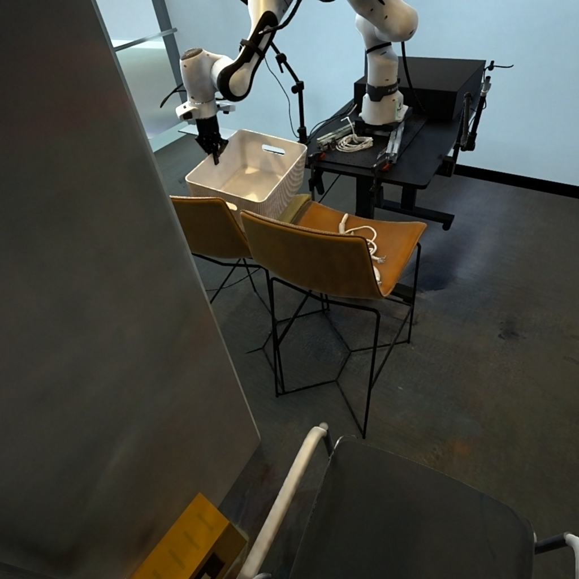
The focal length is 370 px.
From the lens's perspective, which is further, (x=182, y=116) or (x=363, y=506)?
(x=182, y=116)

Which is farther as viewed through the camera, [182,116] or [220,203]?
[182,116]

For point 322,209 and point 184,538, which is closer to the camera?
point 184,538

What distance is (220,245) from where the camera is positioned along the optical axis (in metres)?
1.175

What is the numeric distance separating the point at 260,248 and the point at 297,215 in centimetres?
37.6

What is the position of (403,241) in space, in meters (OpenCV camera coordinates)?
(0.370, -0.154, 1.204)

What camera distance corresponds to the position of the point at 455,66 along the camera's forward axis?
1.755 meters

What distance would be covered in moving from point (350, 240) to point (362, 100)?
1.253 meters

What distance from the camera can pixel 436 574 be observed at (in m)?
0.825

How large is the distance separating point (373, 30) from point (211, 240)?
94.5cm

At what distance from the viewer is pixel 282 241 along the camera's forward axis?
0.959 m

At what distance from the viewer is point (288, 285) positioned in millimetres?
1254

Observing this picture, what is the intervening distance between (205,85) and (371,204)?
86.6cm

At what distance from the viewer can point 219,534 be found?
1.079m

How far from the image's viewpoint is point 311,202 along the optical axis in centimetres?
141.9

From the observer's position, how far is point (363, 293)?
39.31 inches

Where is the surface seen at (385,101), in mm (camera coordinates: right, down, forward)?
(373, -733, 1452)
